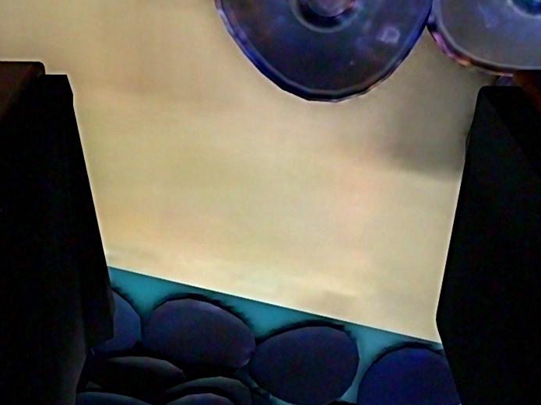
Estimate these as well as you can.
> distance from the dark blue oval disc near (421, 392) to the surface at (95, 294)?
About 0.086 metres
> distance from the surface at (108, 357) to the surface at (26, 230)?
About 0.086 metres
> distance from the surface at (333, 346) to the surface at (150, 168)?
About 0.047 metres
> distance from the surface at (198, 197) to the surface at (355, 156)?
About 0.024 metres
